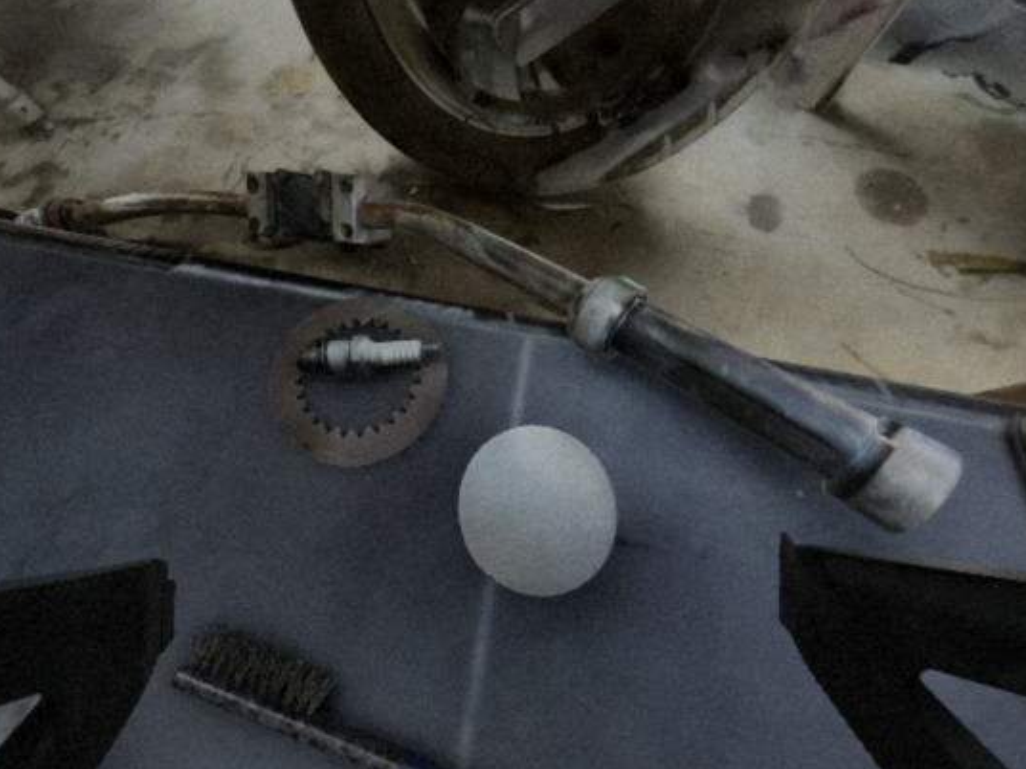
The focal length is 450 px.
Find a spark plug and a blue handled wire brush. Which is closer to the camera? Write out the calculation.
Spark plug: pixel (364, 362), depth ≈ 23.5 cm
Blue handled wire brush: pixel (358, 747), depth ≈ 17.1 cm
Depths: 17.1 < 23.5
Answer: blue handled wire brush
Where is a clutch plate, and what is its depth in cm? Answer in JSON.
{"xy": [326, 448], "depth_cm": 23.0}
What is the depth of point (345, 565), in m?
0.209
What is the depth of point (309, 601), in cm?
20.3
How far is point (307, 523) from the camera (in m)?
0.217
